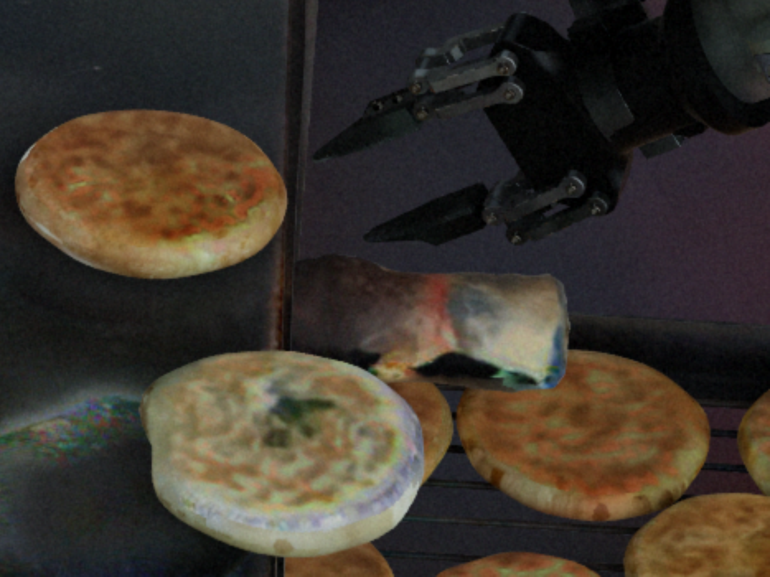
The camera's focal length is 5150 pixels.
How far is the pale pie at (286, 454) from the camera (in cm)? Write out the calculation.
Actual size ≈ 11.4 cm
Endpoints: (152, 454), (423, 454)
Size in pixels = 423 - 152 = 271 px
Distance = focal length × actual size / size in pixels = 5150 × 11.4 / 271 = 216.6 cm
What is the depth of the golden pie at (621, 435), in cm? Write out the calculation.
Actual size ≈ 12.4 cm
Endpoints: (460, 435), (710, 435)
Size in pixels = 710 - 460 = 250 px
Distance = focal length × actual size / size in pixels = 5150 × 12.4 / 250 = 255.4 cm
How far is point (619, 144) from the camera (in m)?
2.177
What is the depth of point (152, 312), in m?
2.278
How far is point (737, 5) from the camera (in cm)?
212.2
